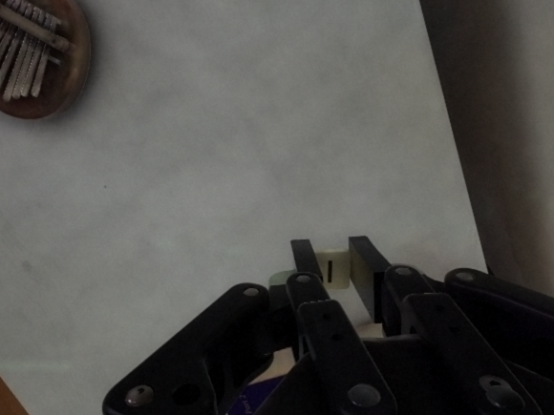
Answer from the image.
What is the depth value of the brown kalimba located at <26, 65>? I need it in cm.
18.5 centimetres
Which sits further from the lens, the surface at <486, 309> or the surface at <297, 155>?
the surface at <297, 155>
is the camera less than 10 centimetres away from the surface at <274, 190>
Write 1 for yes and 0 for no.
0
camera to the surface at <184, 398> distance pls
I need it in cm.
8.0 centimetres
Give the depth of the surface at <487, 249> relative to the camera. I need it in cm.
36.8 centimetres
The surface at <115, 86> is how far from the camera? I need it in cm.
21.4 centimetres
How far does the surface at <540, 86> lie from the point of view of this shot? I need it in cm.
23.0 centimetres
